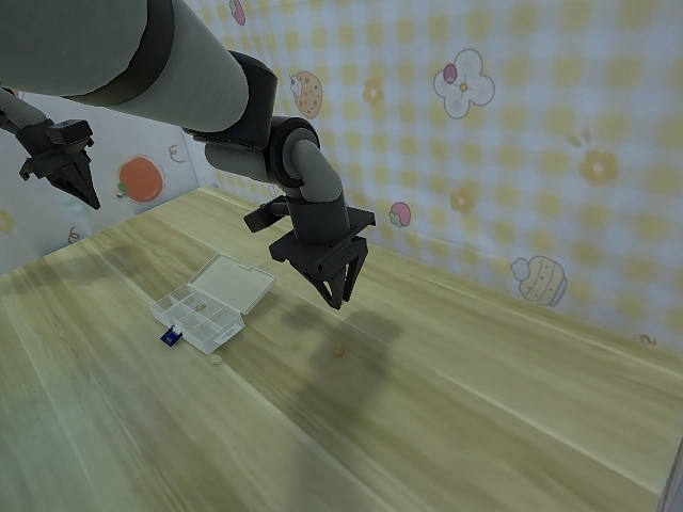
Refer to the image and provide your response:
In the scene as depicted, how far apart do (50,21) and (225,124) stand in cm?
16.3

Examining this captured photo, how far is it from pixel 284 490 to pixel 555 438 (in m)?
0.24

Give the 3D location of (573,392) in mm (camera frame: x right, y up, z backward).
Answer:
(221, -130, -398)

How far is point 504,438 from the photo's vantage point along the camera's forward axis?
370 mm

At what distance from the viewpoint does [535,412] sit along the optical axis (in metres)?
0.39

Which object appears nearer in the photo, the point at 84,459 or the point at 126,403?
the point at 84,459

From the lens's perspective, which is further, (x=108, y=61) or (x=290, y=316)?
(x=290, y=316)

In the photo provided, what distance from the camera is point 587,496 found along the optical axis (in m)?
0.32

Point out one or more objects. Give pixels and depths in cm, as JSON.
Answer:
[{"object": "clear plastic compartment box", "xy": [224, 283], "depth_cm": 61.3}]

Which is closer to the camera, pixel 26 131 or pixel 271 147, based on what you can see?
pixel 271 147

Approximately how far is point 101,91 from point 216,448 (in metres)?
0.36

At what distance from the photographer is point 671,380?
0.39 m

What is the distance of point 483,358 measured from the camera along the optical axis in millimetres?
447

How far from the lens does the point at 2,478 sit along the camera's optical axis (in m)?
0.42

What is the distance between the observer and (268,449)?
39.8cm

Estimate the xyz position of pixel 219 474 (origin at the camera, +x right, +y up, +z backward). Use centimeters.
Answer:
(-11.3, -20.2, -38.5)

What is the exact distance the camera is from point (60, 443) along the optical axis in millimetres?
444

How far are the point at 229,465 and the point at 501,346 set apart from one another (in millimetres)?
304
